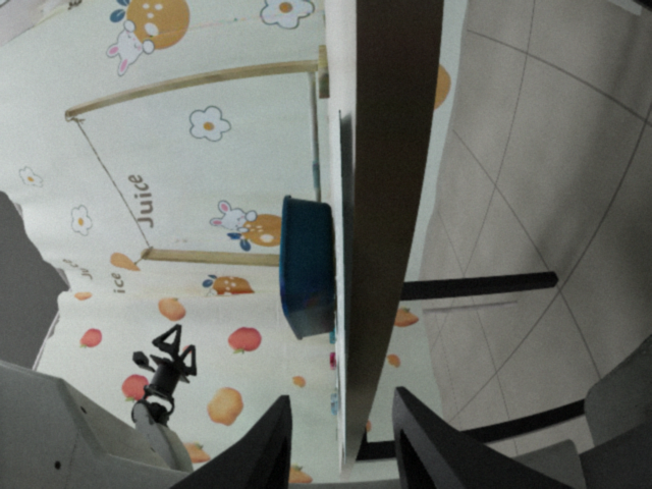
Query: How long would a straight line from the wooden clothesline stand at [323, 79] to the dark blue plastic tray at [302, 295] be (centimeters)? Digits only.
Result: 25.1
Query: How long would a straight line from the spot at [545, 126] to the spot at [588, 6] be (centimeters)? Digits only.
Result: 44.8
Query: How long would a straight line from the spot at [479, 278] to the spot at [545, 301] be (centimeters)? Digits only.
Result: 32.3
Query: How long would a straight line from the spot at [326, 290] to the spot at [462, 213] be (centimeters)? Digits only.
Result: 156.3
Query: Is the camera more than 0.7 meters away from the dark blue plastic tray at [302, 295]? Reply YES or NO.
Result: NO.
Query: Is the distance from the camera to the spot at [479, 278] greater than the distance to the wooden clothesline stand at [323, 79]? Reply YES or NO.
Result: YES.
